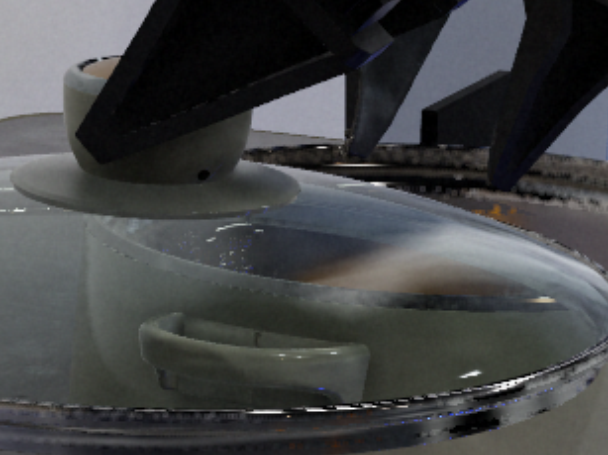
**what depth is the spot at x=412, y=408 at
Roughly is fine.**
Seen from the camera, the spot at x=412, y=408 lies at a depth of 0.64 m.

**How much farther into the scene does the spot at x=8, y=153 lie than the clear lid seen at x=48, y=307? Roughly is fine.**
How much farther the spot at x=8, y=153 is than the clear lid seen at x=48, y=307 from the camera: 1.12 m.

**Less than 1 m between the lens and the spot at x=292, y=101? True or false?**
false

